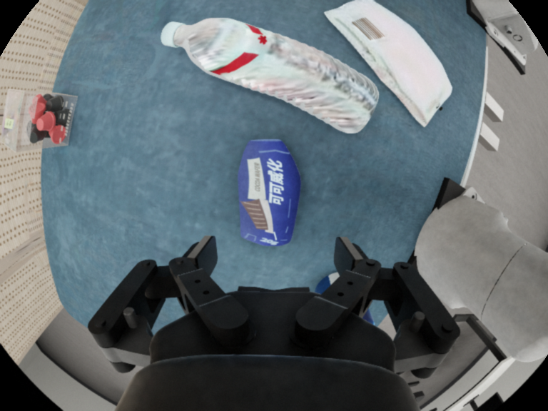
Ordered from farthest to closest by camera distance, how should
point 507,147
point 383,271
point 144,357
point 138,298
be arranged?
point 507,147, point 383,271, point 138,298, point 144,357

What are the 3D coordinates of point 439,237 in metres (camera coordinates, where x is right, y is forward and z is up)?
(0.218, 0.222, -0.042)

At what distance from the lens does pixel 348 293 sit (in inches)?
2.84

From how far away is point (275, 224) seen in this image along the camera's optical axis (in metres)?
0.24

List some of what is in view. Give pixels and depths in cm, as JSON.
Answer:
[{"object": "clear plastic box", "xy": [53, 125], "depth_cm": 18.1}, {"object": "plastic water bottle", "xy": [307, 82], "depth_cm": 16.0}, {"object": "white plastic packet", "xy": [369, 22], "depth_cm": 17.2}, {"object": "blue snack package", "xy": [257, 190], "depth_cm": 22.9}]

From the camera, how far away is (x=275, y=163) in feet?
0.73

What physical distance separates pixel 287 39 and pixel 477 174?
155.6 cm

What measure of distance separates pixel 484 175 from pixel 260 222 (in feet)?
5.35

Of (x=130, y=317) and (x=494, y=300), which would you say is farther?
(x=494, y=300)

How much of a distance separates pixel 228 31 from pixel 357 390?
225 millimetres

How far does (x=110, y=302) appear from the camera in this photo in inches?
2.53

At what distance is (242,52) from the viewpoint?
15.1cm

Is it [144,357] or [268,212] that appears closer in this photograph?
[144,357]

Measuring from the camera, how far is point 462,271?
0.567ft

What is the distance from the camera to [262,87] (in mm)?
177

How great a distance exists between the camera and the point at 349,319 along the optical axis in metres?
0.07

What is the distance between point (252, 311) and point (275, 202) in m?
0.16

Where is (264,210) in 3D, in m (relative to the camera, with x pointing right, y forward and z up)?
(-0.010, 0.232, -0.006)
